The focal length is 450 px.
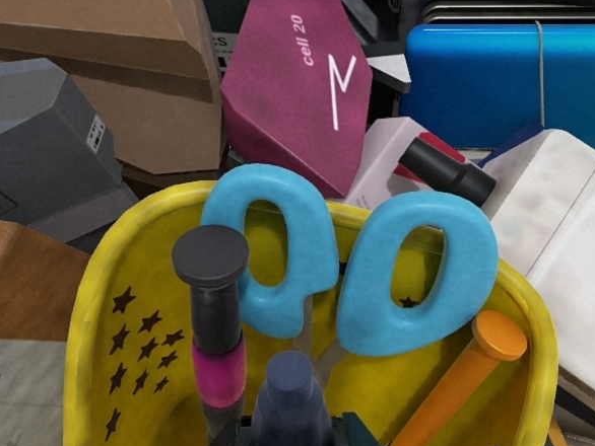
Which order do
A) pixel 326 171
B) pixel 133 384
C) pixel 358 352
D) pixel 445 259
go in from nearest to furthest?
pixel 445 259 → pixel 358 352 → pixel 133 384 → pixel 326 171

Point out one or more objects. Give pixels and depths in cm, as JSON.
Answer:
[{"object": "blue scissors", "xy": [314, 258], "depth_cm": 11.2}, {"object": "magenta carton", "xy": [315, 73], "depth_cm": 20.5}]

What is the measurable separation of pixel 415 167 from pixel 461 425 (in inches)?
3.46

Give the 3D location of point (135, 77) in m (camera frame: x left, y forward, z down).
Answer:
(0.070, 0.193, -0.064)

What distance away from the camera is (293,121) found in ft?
0.627

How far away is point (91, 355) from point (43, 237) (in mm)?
53

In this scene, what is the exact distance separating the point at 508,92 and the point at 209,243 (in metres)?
0.215

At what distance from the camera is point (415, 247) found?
11.9 centimetres

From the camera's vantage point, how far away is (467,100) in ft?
0.830

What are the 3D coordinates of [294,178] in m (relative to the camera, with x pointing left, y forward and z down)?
(0.000, 0.103, -0.011)

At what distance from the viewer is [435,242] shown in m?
0.115

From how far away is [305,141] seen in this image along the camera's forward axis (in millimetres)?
188

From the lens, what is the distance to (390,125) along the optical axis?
0.657 feet

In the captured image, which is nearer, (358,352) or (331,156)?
(358,352)

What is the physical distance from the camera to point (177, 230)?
0.120 metres

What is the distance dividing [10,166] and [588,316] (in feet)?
0.676

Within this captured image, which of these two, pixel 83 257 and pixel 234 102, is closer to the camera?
pixel 83 257

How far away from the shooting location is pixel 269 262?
132 mm
